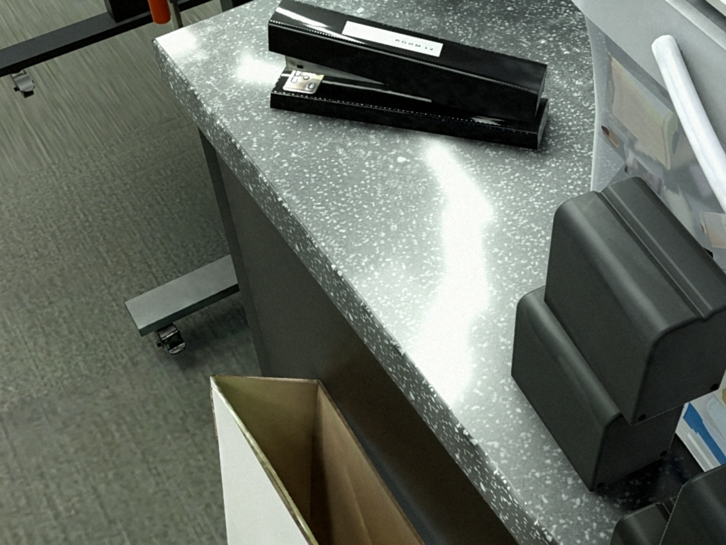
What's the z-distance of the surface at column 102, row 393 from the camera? Approximately 151.1 cm
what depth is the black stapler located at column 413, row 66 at Approximately 53.5 cm
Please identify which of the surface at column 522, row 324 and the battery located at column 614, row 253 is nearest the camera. The battery located at column 614, row 253
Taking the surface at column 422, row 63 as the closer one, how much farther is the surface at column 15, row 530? Approximately 83.7 cm
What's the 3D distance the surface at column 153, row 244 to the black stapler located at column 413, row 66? Approximately 124.9 cm
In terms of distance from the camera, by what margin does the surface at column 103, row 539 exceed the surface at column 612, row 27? Approximately 106.1 cm
